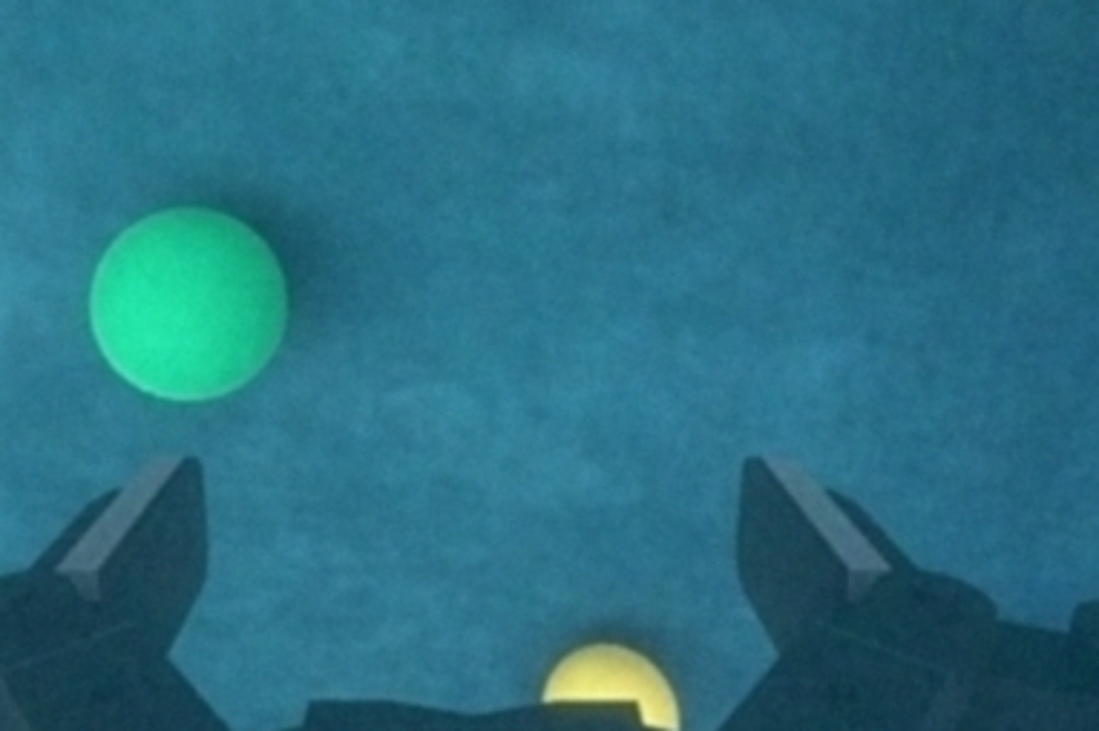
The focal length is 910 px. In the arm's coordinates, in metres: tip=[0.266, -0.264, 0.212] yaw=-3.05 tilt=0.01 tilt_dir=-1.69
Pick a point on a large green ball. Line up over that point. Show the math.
Large green ball: pixel (217, 286)
Going straight down, the gripper lands at: (469, 277)
Offset right in the image ≈ -0.078 m
Offset up in the image ≈ 0.008 m
Image right, in the arm's axes = (cos(yaw), sin(yaw)) = (cos(-3.05), sin(-3.05)) = (-0.996, -0.091)
Image up, in the arm's axes = (-sin(yaw), cos(yaw)) = (0.091, -0.996)
Move = offset right · image right + offset up · image up = -0.078 · (-0.996, -0.091) + 0.008 · (0.091, -0.996) = (0.078, -0.001) m
Goal = tip + move = (0.266, -0.264) + (0.078, -0.001) = (0.344, -0.265) m
Distance to move = √(0.078² + (-0.001)²) = 0.078 m
Lined up before the move (within 0.02 m)? 0.078 ≥ 0.02, so no
